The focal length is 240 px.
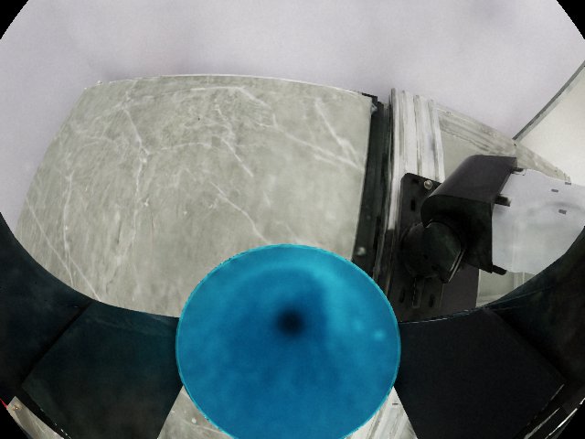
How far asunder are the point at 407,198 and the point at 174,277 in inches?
11.84

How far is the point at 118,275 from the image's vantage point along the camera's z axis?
0.831ft

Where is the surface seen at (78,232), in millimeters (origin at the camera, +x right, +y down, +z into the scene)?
(-347, 21, 272)

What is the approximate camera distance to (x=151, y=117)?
33.4 cm

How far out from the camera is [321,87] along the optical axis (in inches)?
13.59

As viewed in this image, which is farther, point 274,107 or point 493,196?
point 274,107

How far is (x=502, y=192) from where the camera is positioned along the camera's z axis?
108 millimetres

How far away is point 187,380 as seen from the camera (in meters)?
0.070

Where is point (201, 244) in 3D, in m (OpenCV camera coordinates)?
(-0.109, 0.030, 0.267)

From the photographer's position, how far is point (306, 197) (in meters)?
0.285

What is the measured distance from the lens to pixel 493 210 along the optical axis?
107mm

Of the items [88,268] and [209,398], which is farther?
[88,268]

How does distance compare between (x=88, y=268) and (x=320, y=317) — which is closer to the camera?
(x=320, y=317)

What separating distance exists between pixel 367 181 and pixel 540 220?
0.818 feet

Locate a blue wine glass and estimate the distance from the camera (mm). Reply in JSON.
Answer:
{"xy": [284, 320], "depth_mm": 174}

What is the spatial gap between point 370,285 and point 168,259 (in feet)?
0.843

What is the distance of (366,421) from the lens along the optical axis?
2.46 inches

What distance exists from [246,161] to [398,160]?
0.210m
